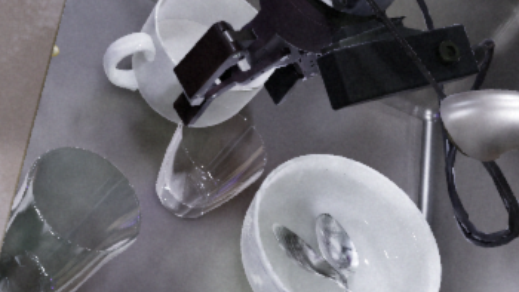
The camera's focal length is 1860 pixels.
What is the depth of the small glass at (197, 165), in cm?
147.8
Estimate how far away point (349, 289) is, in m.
1.448
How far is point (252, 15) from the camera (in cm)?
154.3
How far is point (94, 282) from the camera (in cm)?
139.7
